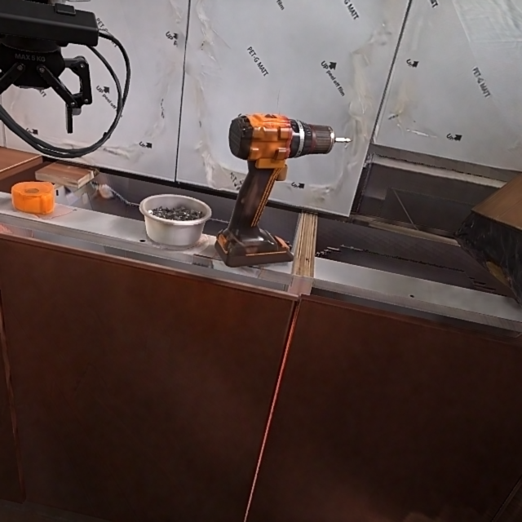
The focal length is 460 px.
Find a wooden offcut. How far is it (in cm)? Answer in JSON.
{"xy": [76, 175], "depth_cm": 92.9}
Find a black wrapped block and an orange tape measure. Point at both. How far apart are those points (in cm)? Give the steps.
Black wrapped block: at (484, 236), depth ≈ 82.3 cm
Orange tape measure: at (33, 198), depth ≈ 73.6 cm
Gap in the image plane ≈ 77.4 cm
Depth gap = 82.3 − 73.6 = 8.7 cm
Straight-line distance = √(gap in the image plane² + depth gap²) = √(77.4² + 8.7²) = 77.9 cm
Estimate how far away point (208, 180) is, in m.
0.942
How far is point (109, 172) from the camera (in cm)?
101.6
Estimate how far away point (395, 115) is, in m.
0.839
